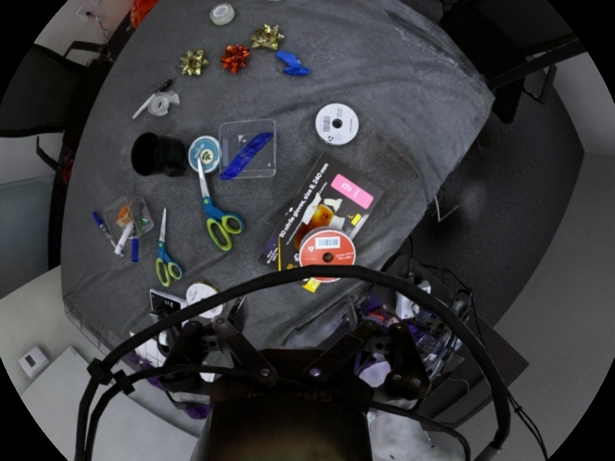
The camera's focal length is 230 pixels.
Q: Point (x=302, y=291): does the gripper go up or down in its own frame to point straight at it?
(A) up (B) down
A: (B)
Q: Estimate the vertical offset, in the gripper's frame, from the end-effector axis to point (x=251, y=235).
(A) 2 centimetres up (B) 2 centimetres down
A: (B)
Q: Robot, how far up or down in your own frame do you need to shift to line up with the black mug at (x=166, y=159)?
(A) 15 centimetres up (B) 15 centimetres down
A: (A)
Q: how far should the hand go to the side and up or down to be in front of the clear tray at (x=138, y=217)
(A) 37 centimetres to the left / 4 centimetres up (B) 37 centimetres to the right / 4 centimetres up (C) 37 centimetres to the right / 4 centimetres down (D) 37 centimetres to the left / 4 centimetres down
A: (A)
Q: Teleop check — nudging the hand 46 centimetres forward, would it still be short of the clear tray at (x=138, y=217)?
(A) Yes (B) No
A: (B)
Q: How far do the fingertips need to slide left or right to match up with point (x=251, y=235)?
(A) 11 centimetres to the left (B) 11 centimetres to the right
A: (A)
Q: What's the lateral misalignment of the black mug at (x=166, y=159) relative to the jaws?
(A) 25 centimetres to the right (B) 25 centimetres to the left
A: (B)
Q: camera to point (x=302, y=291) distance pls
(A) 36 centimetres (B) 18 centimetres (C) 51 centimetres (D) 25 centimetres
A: (C)
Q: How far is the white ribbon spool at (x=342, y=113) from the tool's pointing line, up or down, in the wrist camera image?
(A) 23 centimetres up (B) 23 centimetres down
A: (A)
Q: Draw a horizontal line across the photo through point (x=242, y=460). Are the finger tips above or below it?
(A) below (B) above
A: (B)
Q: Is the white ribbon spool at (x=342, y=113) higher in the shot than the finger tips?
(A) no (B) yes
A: (B)
